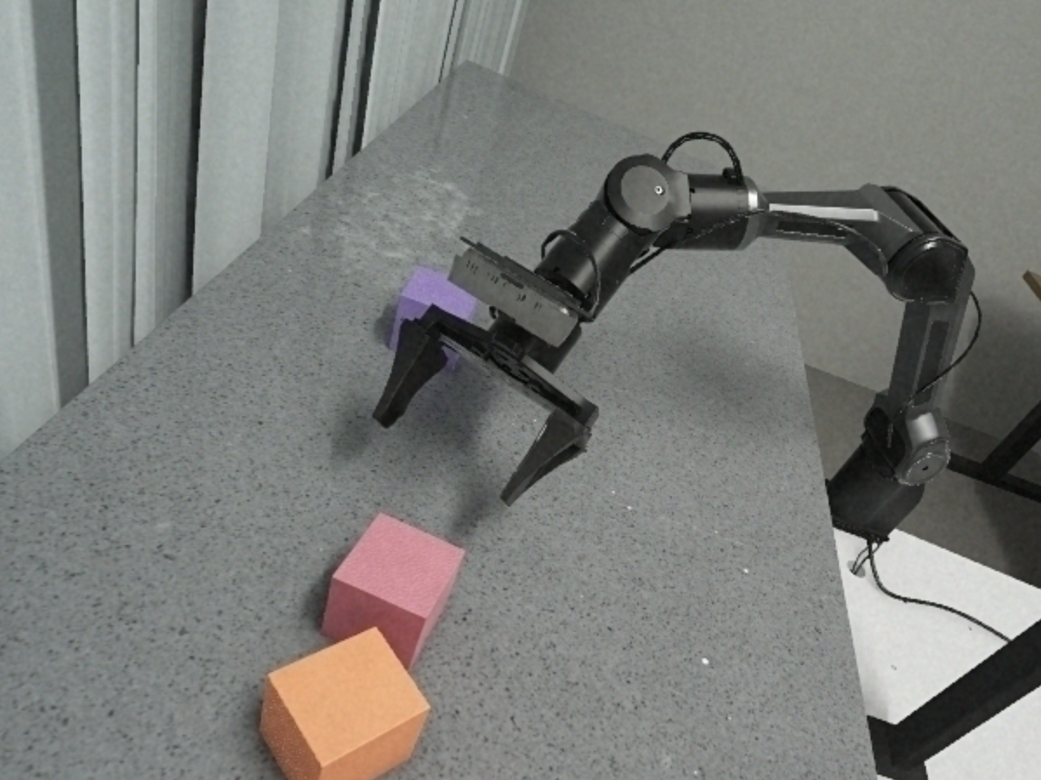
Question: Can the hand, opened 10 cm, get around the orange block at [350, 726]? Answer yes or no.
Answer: yes

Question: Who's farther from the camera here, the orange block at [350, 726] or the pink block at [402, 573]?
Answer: the pink block

